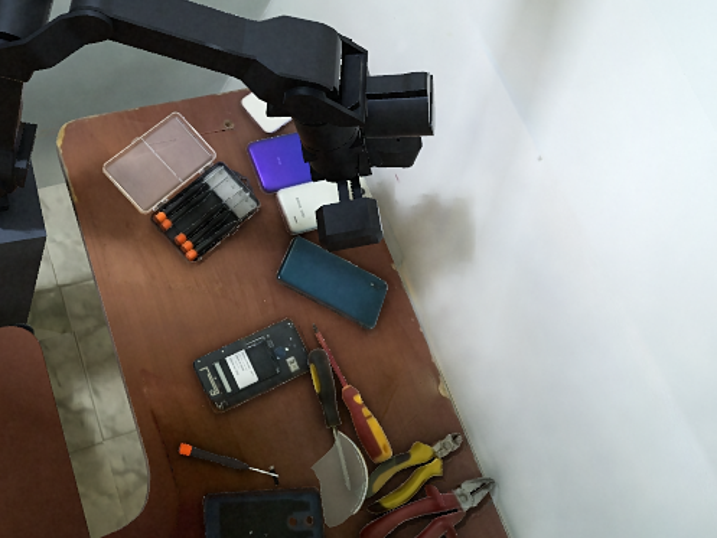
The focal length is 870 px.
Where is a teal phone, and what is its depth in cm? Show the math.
Pixel: (299, 266)
Edges: (284, 257), (380, 307)
Span in the image = √((380 − 284)² + (307 − 257)²) = 108 px
Real span ≈ 14.3 cm
Depth = focal length × real span / span in the image = 870 × 14.3 / 108 = 115.2 cm
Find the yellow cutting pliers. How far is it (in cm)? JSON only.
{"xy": [420, 456], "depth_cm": 106.6}
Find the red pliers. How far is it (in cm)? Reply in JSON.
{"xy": [462, 494], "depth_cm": 105.8}
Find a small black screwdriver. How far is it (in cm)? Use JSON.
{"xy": [222, 459], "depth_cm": 100.2}
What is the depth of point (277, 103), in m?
0.748
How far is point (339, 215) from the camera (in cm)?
84.9
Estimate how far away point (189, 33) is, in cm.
69.8
